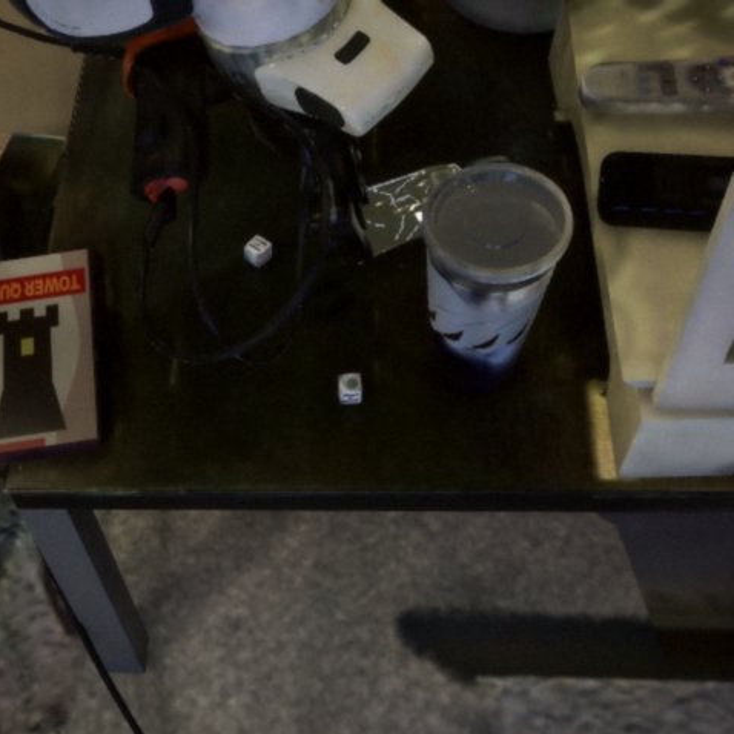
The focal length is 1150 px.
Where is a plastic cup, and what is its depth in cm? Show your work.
Location: (492, 238)
Edges: (427, 252), (540, 302)
Span in pixels = sqrt((540 - 427)^2 + (302 - 252)^2) = 124 px
Real span: about 8.0 cm
Distance from the camera = focal length * real span / span in pixels = 1150 * 8.0 / 124 = 74.2 cm
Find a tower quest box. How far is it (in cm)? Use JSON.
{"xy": [51, 327], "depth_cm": 87.1}
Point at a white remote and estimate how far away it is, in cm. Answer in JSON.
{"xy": [708, 80], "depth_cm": 81.7}
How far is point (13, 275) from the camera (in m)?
0.904
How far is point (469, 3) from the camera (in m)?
1.021
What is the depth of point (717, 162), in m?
0.779
